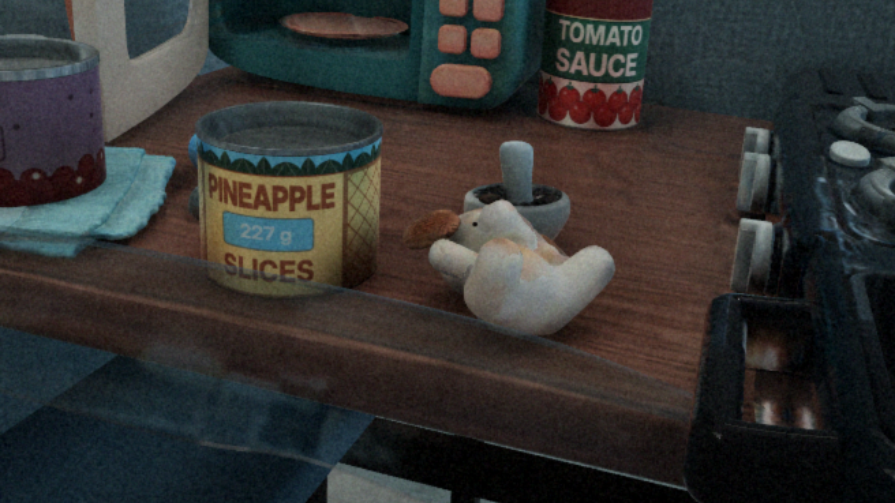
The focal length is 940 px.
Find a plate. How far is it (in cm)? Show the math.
Pixel: (358, 26)
Edges: (278, 21), (406, 29)
Size in the image = √((406 − 278)² + (29 − 21)²) = 128 px
Physical size ≈ 8.6 cm
Depth = focal length × physical size ÷ size in the image = 940 × 8.6 ÷ 128 = 63.2 cm
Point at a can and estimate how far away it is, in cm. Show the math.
Pixel: (588, 27)
Edges: (541, 51), (646, 61)
Size in the image = √((646 − 541)² + (61 − 51)²) = 105 px
Physical size ≈ 6.4 cm
Depth = focal length × physical size ÷ size in the image = 940 × 6.4 ÷ 105 = 57.3 cm
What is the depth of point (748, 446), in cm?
20.7
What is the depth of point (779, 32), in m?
0.632
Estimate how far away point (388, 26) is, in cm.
65.6
